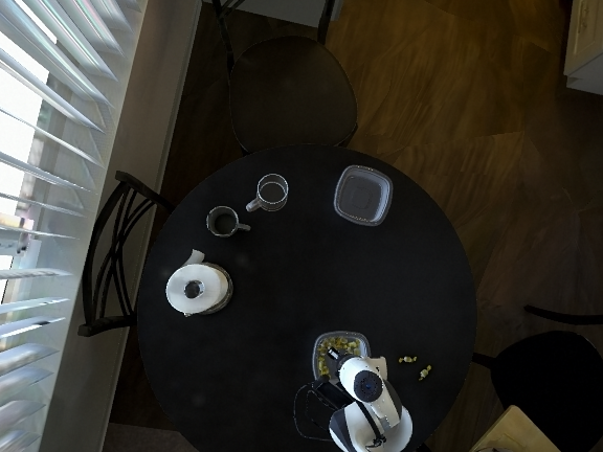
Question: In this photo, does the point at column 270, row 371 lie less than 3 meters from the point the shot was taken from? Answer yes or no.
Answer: yes

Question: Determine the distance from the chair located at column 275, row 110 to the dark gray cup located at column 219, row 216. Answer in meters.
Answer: 0.55

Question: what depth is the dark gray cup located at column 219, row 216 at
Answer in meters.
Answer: 1.54

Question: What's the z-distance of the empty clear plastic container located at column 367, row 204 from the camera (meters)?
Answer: 1.59

